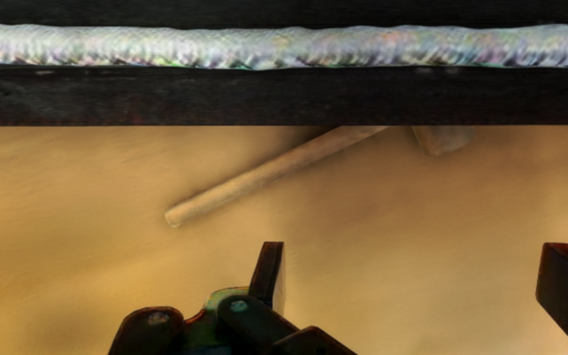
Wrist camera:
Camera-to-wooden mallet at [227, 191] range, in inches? 10.3
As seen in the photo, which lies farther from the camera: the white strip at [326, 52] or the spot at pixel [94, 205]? spot at pixel [94, 205]
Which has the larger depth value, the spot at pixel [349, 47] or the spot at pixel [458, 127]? spot at pixel [458, 127]
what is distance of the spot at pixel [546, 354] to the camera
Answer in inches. 11.4
